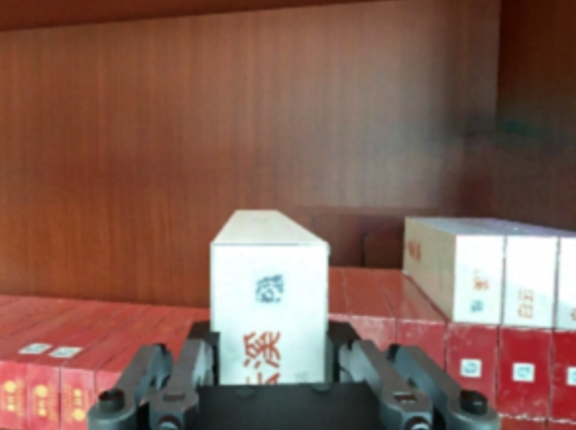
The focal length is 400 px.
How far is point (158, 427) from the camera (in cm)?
8.2
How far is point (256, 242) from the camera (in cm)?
15.4
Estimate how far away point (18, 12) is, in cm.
76.2
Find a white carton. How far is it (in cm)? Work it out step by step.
Position in the image: (286, 258)
Edge pixels: (210, 297), (327, 297)
Size in the image = 327 - 210 = 117 px
True size ≈ 4.5 cm
Distance from the camera = focal length · true size / size in the image = 400 · 4.5 / 117 = 15.4 cm
